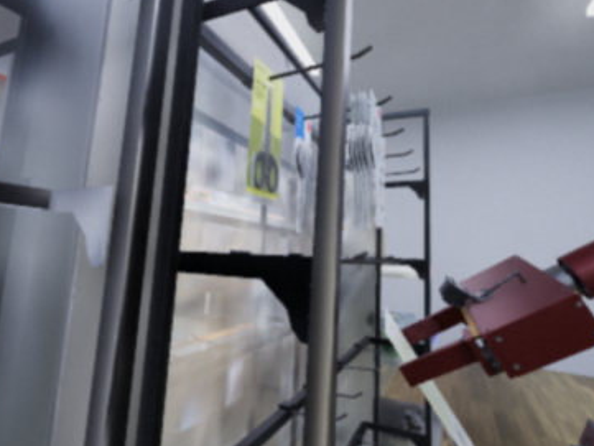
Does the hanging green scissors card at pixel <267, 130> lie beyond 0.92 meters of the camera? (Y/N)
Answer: N
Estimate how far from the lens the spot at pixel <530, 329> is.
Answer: approximately 0.297 meters
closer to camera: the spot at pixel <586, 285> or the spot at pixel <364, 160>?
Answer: the spot at pixel <586, 285>
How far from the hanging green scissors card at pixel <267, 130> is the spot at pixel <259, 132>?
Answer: approximately 0.014 meters
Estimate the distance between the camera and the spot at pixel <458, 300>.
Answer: approximately 0.379 meters
